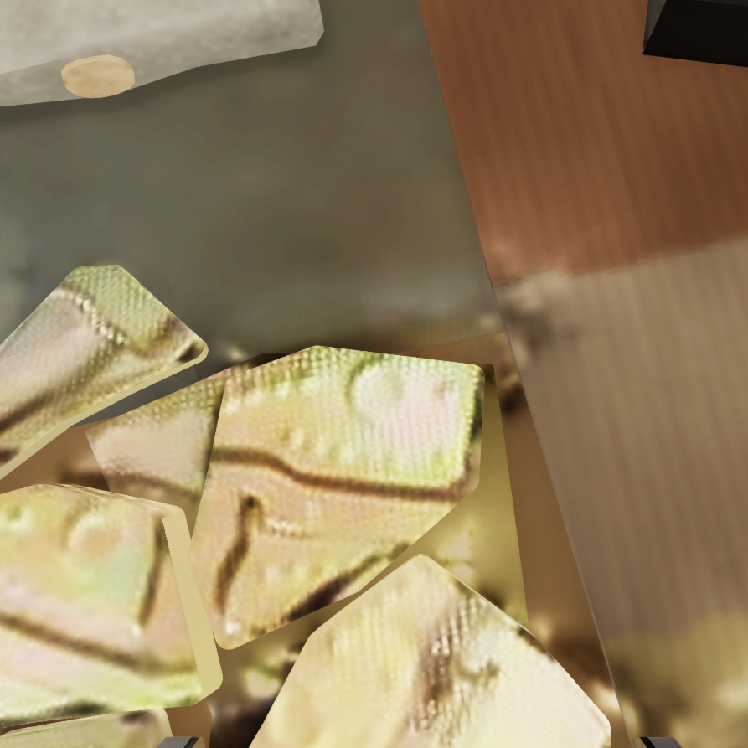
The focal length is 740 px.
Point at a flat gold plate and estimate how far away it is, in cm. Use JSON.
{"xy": [121, 585], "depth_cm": 15.5}
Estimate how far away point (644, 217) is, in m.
0.183
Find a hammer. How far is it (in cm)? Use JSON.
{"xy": [73, 48], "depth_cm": 17.4}
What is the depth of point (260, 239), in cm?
18.8
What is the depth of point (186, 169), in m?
0.193
